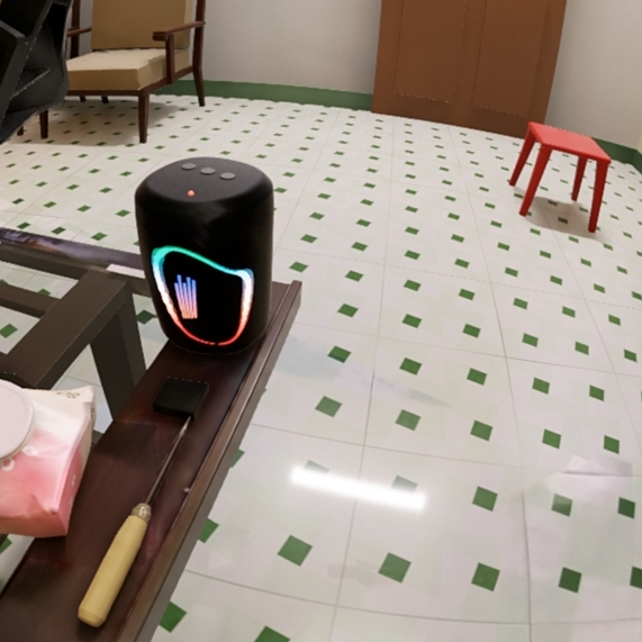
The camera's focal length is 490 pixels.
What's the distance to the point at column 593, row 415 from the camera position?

934 mm

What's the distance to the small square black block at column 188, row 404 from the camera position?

324 mm

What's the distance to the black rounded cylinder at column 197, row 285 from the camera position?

315 mm

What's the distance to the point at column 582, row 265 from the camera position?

1417 mm

